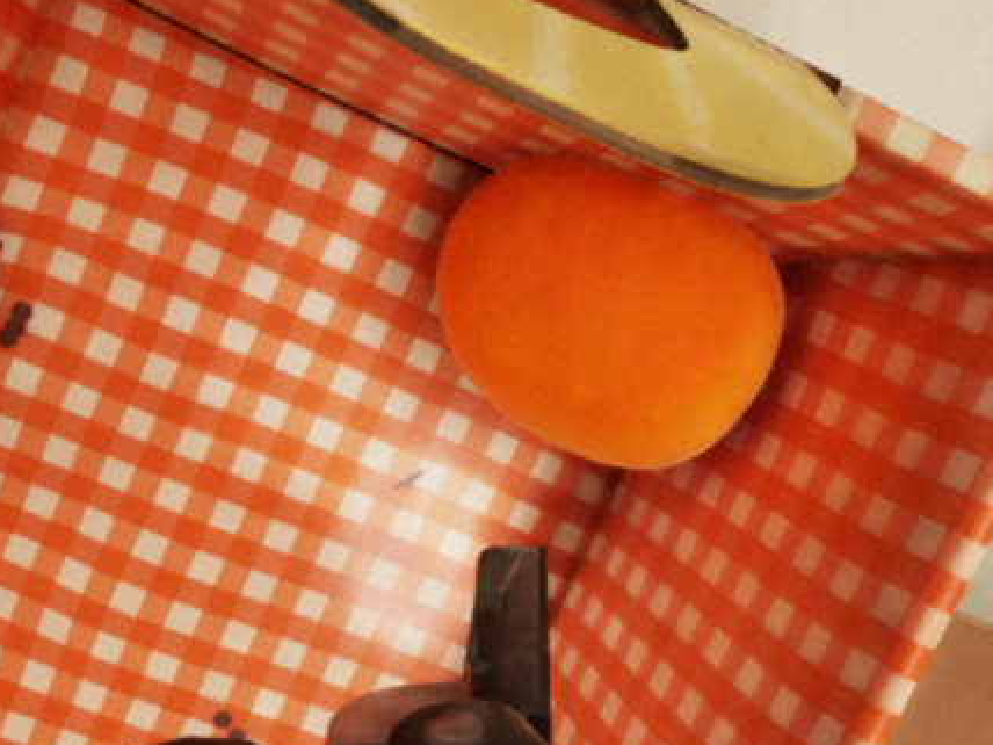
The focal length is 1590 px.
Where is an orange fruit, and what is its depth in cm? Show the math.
Location: (669, 302)
Opposite edges: (441, 249), (765, 378)
Apparent span = √((765 - 441)² + (378 - 249)²) = 349 px
Real span ≈ 5.6 cm
Distance = focal length · real span / apparent span = 1590 · 5.6 / 349 = 25.5 cm
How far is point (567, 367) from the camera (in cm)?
24.6
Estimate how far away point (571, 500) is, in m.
0.301
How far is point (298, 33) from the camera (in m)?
0.241
